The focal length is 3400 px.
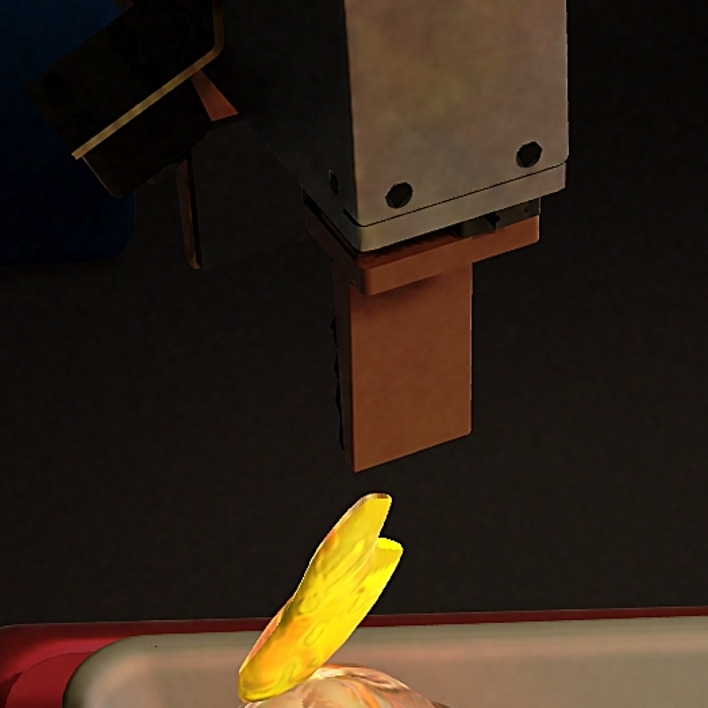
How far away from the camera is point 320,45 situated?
1.992 ft

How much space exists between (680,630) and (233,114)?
0.22 meters

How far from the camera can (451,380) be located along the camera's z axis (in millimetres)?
687

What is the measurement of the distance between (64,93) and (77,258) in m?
1.66

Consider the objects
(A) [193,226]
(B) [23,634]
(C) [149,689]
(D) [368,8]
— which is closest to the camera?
(D) [368,8]

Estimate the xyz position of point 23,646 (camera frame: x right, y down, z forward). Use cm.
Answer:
(-9.2, 8.2, 95.3)

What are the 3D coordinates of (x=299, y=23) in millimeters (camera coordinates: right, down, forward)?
(-10, -60, 614)

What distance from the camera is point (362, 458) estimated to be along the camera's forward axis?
27.14 inches

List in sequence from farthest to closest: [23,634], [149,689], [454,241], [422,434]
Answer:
[23,634] > [149,689] > [422,434] > [454,241]

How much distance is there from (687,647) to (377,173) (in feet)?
0.98

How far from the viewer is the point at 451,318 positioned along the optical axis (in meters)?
0.68

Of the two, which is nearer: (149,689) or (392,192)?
(392,192)

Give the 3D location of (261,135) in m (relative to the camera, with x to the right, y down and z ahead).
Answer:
(-0.018, -0.042, 0.653)

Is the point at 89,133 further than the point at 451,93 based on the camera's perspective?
Yes

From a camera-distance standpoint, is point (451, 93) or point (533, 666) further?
point (533, 666)

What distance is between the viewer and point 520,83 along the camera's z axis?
61.7 centimetres

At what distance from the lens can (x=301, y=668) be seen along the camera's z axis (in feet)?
2.55

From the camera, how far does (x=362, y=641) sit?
2.867 ft

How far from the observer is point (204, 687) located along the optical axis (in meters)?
0.87

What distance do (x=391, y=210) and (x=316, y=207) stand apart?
3.3 centimetres

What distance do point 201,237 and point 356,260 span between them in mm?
113

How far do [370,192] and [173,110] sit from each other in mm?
63

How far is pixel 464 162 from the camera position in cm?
62.1
